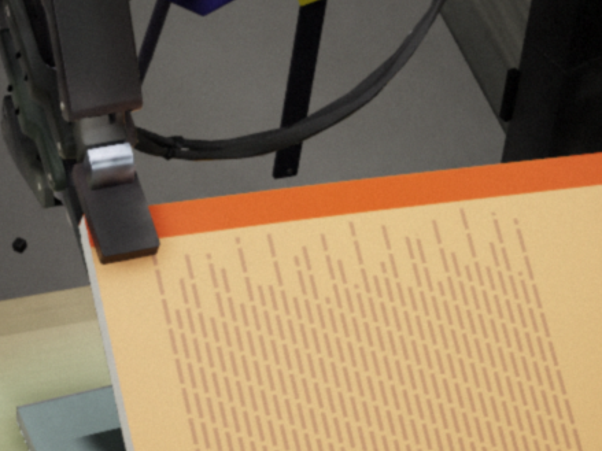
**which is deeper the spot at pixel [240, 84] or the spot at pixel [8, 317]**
spot at pixel [240, 84]

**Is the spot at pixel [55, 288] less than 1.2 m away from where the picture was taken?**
no

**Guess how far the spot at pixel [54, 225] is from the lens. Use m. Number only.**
2.52

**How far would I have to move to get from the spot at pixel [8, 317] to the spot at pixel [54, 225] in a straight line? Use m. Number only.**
1.43

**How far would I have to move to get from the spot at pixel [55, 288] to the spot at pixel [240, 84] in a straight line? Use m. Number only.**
0.34

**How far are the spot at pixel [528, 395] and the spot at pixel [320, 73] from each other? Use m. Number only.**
1.75

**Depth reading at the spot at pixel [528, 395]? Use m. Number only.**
0.98

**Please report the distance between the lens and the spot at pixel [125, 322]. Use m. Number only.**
0.95

